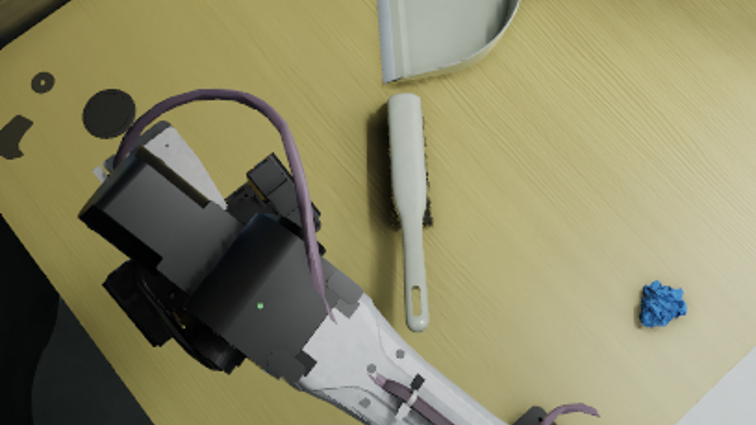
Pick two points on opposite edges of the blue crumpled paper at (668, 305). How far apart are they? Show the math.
True span ≈ 4.7 cm
Edge pixels: (641, 302), (687, 308)
Apparent span = √((687 - 641)² + (308 - 302)²) = 46 px
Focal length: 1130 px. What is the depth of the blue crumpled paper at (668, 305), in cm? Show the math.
Depth = focal length × true span / apparent span = 1130 × 4.7 / 46 = 115.5 cm
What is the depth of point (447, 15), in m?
1.292
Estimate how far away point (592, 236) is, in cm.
119.3
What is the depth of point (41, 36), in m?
1.282
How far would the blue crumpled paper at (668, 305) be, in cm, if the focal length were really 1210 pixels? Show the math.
Depth = focal length × true span / apparent span = 1210 × 4.7 / 46 = 123.6 cm
